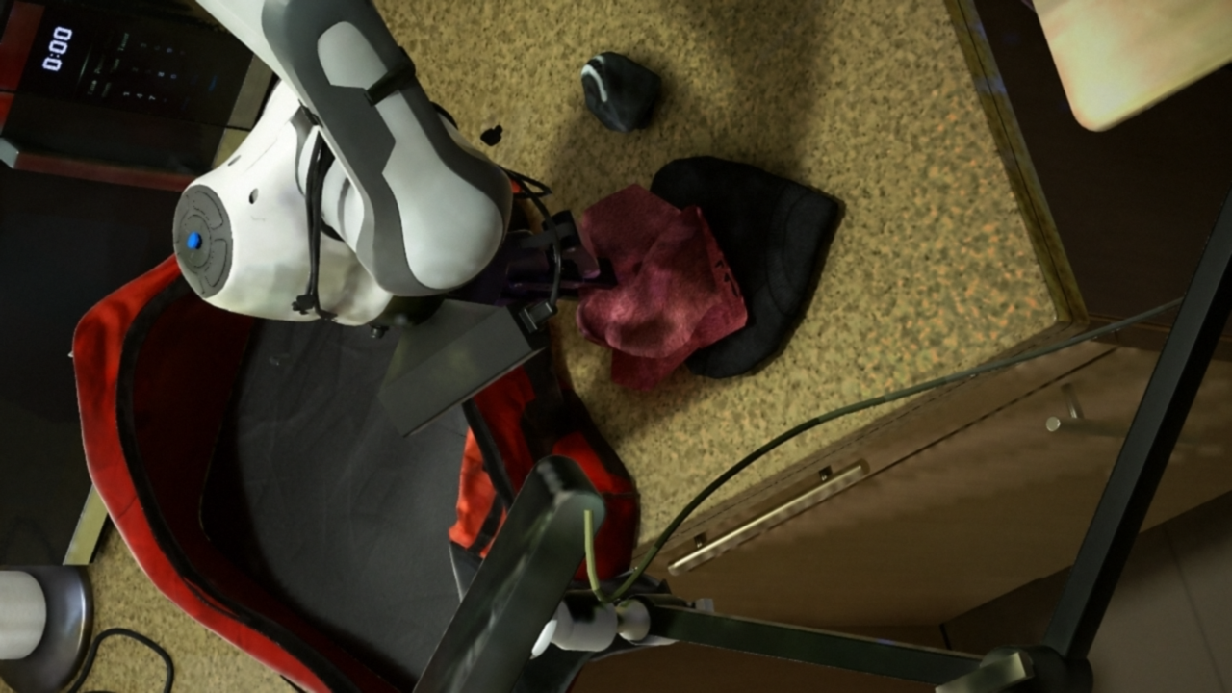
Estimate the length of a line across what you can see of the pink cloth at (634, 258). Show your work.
Actual size ≈ 13.0 cm
Endpoints: (604, 198), (685, 359)
Apparent size = √((685 − 604)² + (359 − 198)²) = 180 px
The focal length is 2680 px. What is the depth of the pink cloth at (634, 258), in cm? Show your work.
Distance = focal length × actual size / apparent size = 2680 × 13.0 / 180 = 193.6 cm
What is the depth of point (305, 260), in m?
1.641
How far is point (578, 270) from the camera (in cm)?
183.0
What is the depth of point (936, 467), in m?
2.095
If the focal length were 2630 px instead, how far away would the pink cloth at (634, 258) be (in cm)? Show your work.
Distance = focal length × actual size / apparent size = 2630 × 13.0 / 180 = 189.9 cm
